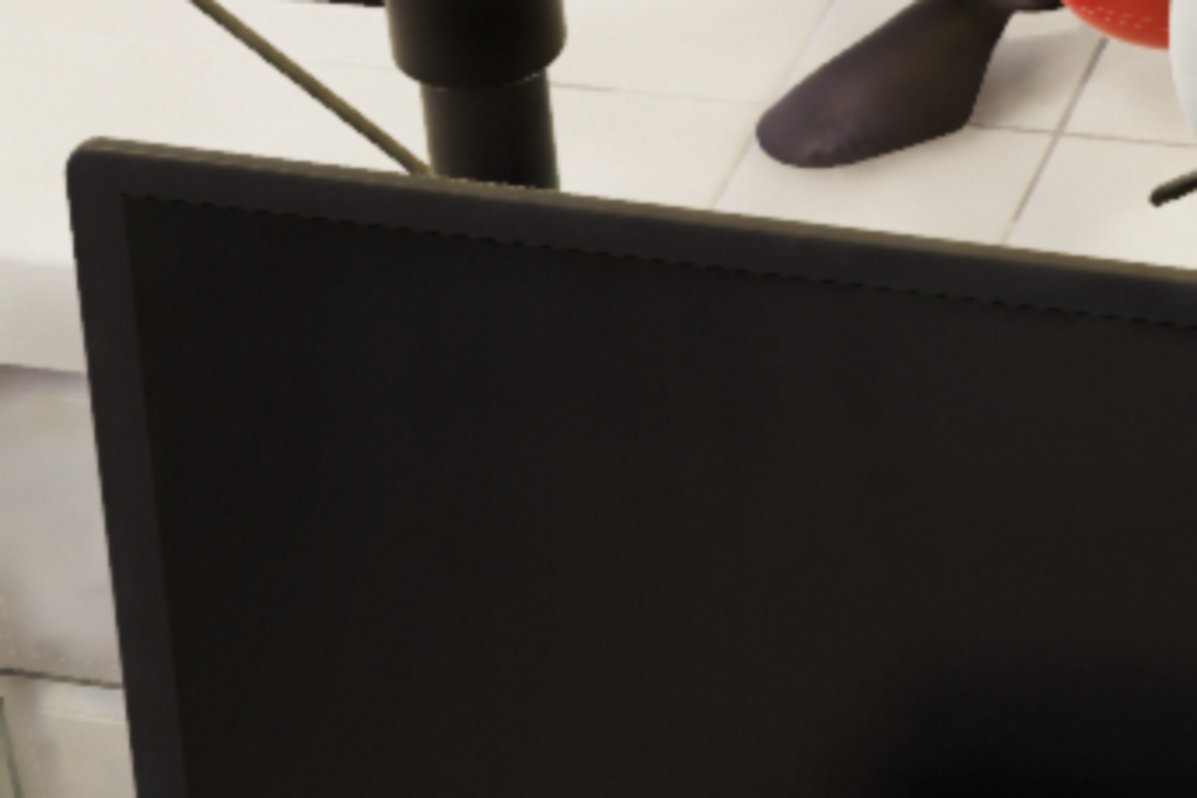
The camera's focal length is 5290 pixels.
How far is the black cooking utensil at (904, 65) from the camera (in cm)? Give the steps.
Physical span ≈ 4.8 cm
Edge pixels: (878, 27), (951, 132)
Span in the image = √((951 - 878)² + (132 - 27)²) = 128 px
Depth = focal length × physical span / span in the image = 5290 × 4.8 / 128 = 198.4 cm
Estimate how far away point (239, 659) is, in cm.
108.9
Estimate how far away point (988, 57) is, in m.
1.945
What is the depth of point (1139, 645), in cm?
103.0
